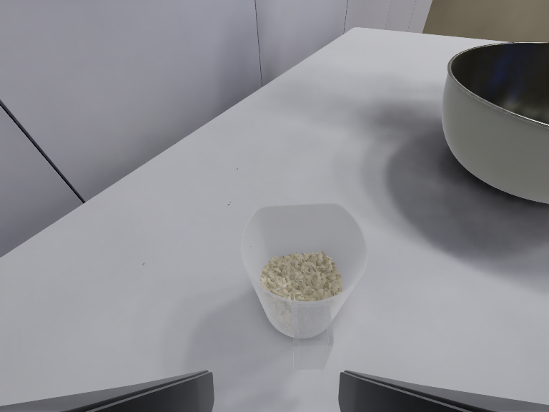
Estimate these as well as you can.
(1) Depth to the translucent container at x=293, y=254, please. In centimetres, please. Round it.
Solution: 19 cm.
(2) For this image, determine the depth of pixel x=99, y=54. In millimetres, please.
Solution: 296 mm.
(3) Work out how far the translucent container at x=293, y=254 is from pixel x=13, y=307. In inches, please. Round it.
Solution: 9 in.
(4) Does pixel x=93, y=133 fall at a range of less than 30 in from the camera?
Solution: Yes.
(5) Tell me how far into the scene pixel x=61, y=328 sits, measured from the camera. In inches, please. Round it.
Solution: 8 in.
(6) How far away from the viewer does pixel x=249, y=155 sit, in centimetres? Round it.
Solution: 33 cm.
